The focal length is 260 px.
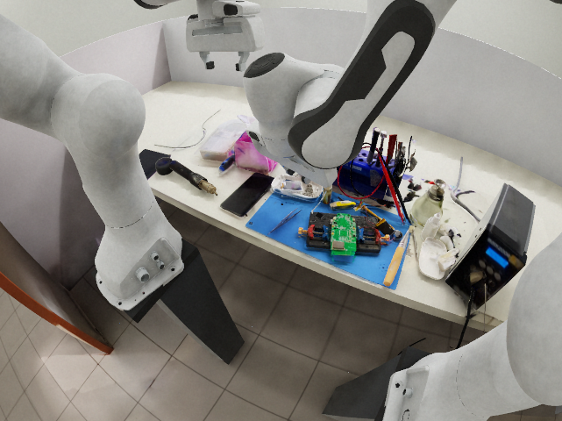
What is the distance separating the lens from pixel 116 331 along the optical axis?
1.121 meters

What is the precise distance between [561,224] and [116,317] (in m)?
2.108

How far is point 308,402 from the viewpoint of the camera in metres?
0.914

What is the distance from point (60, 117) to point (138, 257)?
0.279m

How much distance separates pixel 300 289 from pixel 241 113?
0.921 meters

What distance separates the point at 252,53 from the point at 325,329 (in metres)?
1.386

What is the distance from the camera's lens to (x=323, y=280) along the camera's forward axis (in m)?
1.359

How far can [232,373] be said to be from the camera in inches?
40.06

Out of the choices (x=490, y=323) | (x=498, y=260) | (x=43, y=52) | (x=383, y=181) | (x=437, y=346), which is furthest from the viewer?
(x=437, y=346)

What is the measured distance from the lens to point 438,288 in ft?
1.484

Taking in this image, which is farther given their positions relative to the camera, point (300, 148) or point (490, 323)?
point (490, 323)

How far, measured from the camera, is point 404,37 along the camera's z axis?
0.626ft

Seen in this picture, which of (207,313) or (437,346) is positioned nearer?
(207,313)

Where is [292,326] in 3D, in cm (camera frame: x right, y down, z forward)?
(5.8, 57.2, 118.2)

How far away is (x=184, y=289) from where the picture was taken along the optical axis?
0.554 m

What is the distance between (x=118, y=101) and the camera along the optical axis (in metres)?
0.220

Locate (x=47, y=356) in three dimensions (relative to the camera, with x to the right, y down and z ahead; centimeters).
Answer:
(-138.6, 92.1, 92.0)
